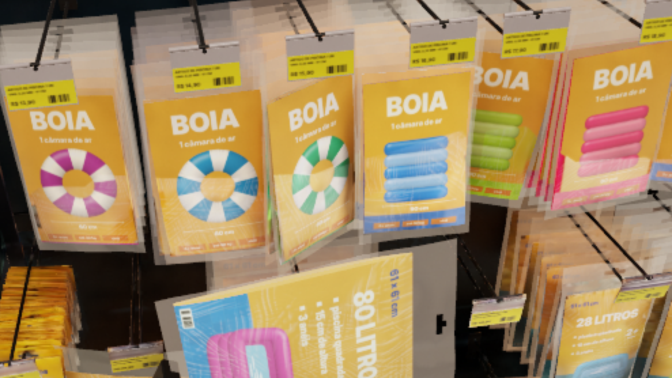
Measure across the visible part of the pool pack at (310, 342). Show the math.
Actual size ≈ 34.7 cm
Edge pixels: (179, 372), (455, 310)
Size in pixels = sqrt((455 - 179)^2 + (372 - 310)^2) = 283 px
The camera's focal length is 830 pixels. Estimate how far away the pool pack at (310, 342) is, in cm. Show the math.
Depth = focal length * actual size / size in pixels = 830 * 34.7 / 283 = 101.8 cm
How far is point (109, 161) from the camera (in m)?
1.14
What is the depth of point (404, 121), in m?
1.10
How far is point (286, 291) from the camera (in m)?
0.95
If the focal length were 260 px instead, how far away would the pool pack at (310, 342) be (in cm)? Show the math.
Depth = focal length * actual size / size in pixels = 260 * 34.7 / 283 = 31.9 cm
